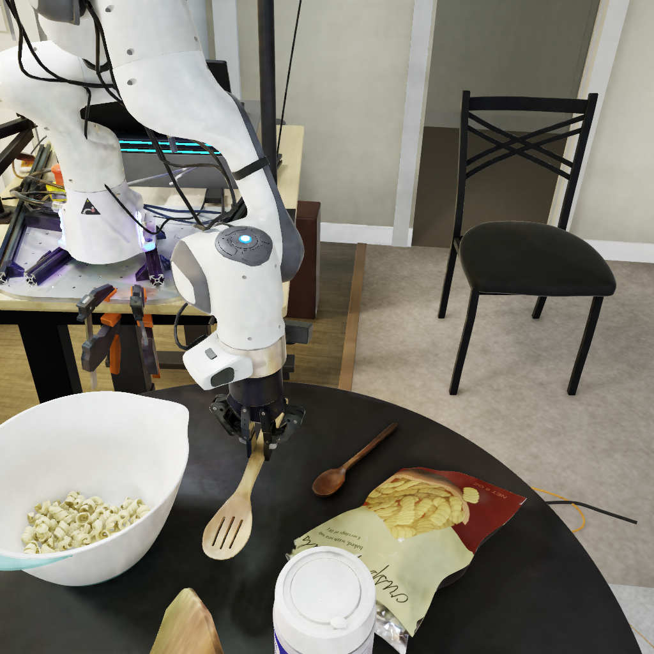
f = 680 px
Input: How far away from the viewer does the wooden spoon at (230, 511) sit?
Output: 91.5cm
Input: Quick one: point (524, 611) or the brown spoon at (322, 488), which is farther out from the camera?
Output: the brown spoon at (322, 488)
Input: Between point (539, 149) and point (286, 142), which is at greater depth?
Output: point (539, 149)
